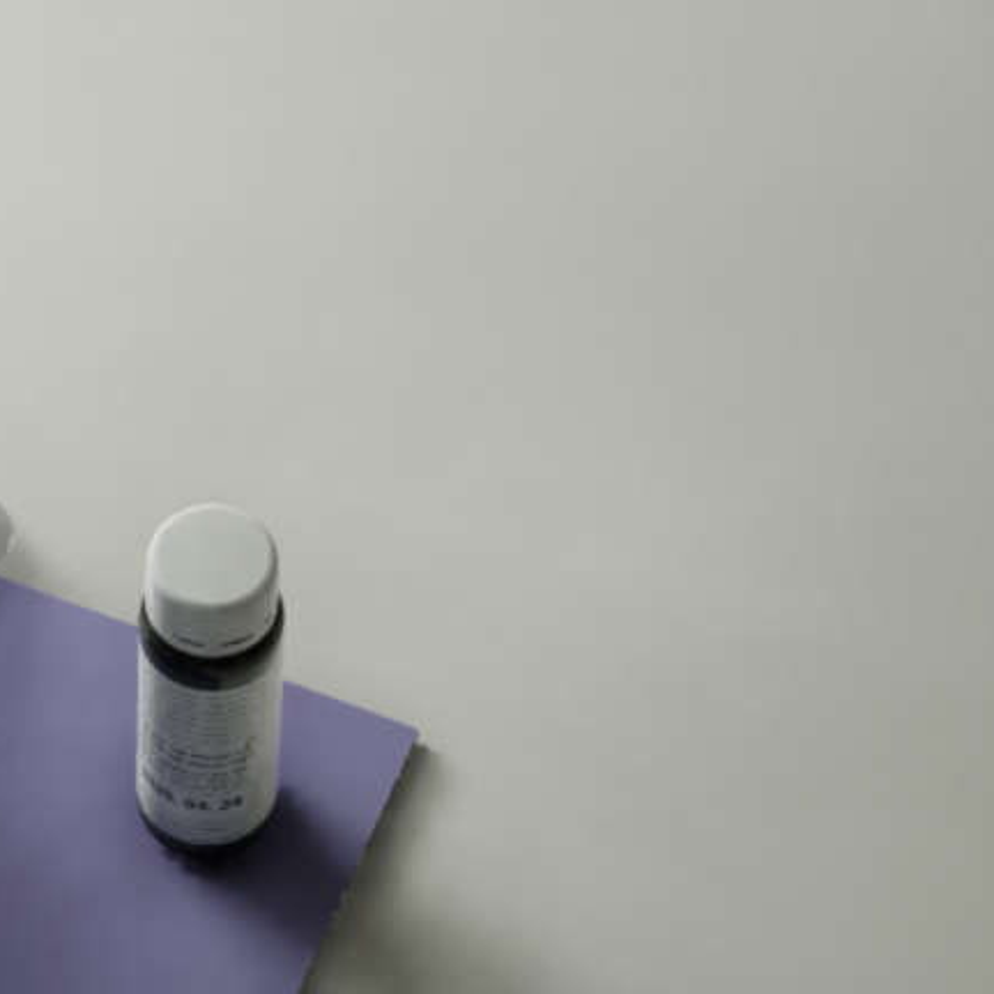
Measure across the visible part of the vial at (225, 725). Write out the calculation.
True span ~ 2.3 cm
Opposite edges: (138, 724), (280, 726)
Apparent span = sqrt((280 - 138)**2 + (726 - 724)**2) = 142 px
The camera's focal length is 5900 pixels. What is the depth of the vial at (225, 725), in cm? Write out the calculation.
Distance = focal length * true span / apparent span = 5900 * 2.3 / 142 = 95.6 cm
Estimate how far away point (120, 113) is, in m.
1.093
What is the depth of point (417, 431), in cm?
105.4
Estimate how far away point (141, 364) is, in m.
1.062
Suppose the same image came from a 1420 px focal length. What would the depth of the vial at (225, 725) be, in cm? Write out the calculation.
Distance = focal length * true span / apparent span = 1420 * 2.3 / 142 = 23.0 cm
